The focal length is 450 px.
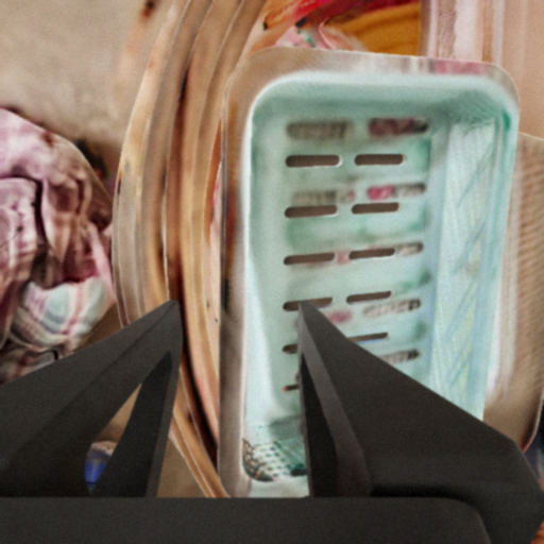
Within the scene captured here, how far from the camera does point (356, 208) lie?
16.0 centimetres

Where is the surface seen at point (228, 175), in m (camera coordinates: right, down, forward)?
(-0.011, -0.025, 0.117)

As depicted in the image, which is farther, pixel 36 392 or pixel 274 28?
pixel 274 28

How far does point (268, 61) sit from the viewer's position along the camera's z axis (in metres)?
0.11

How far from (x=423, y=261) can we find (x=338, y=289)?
0.04 metres

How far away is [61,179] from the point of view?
285 millimetres

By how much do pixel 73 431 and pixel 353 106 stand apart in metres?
0.12

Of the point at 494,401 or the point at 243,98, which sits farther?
the point at 494,401

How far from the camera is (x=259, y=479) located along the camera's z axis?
15.1 centimetres

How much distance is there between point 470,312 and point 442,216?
3.5 cm

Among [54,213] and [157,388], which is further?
[54,213]

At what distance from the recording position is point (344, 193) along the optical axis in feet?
0.50

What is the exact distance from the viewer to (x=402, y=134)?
0.499 ft

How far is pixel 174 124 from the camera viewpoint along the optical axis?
0.546 ft

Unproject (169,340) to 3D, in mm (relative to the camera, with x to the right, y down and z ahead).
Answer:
(-26, 17, 113)

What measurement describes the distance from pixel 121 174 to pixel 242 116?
0.403 ft

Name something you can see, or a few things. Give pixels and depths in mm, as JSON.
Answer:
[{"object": "light green soap dish", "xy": [354, 102], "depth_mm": 141}]

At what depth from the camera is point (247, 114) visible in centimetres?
11.5
